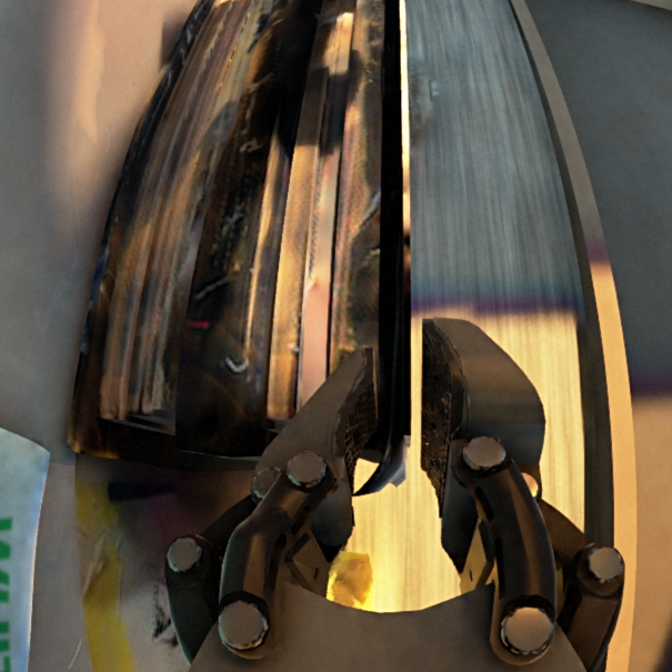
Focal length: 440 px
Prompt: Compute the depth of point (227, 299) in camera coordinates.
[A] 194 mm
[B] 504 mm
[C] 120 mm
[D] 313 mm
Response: A

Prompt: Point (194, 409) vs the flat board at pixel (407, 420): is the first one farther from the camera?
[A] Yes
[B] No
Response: A

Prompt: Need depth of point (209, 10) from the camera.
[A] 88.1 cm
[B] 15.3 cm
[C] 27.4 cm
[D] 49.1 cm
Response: C

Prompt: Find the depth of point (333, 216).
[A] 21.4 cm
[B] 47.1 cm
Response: A

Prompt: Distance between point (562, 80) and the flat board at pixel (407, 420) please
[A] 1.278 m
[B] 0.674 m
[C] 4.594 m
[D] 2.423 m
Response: A

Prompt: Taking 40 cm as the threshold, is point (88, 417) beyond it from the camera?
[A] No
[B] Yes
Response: A

